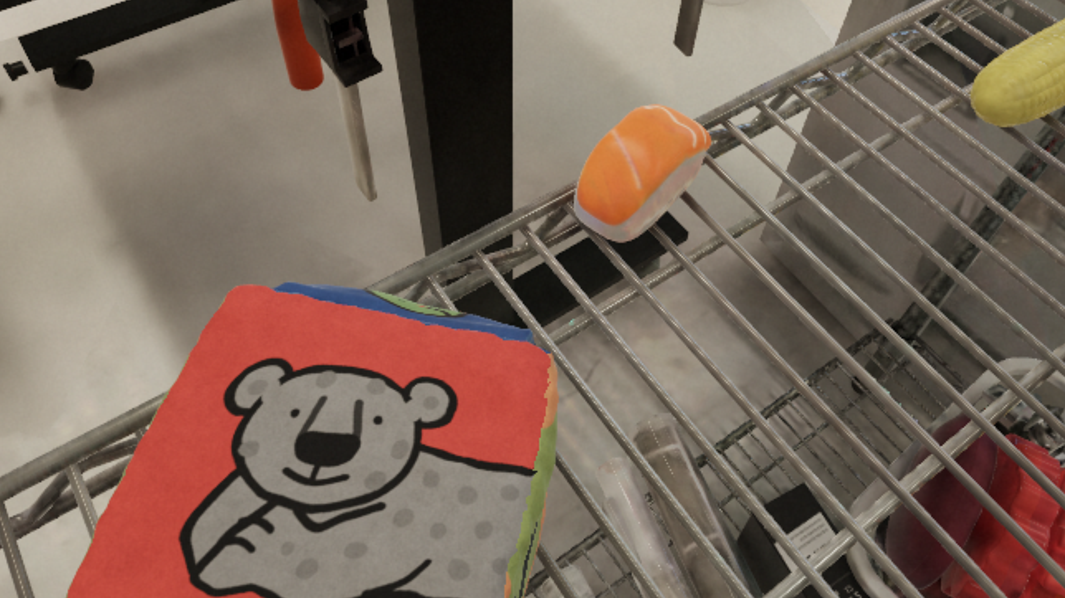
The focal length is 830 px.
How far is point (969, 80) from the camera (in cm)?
80.2
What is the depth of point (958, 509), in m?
0.619
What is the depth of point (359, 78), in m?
0.419
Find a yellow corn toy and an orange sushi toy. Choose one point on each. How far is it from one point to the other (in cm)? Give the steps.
Yellow corn toy: pixel (1021, 80), depth ≈ 33.3 cm
Orange sushi toy: pixel (624, 204), depth ≈ 28.9 cm
Offset in the image plane ≈ 17.0 cm
Depth offset = 33.3 − 28.9 = 4.4 cm
Distance = √(offset in the image plane² + depth offset²) = √(17.0² + 4.4²) = 17.6 cm
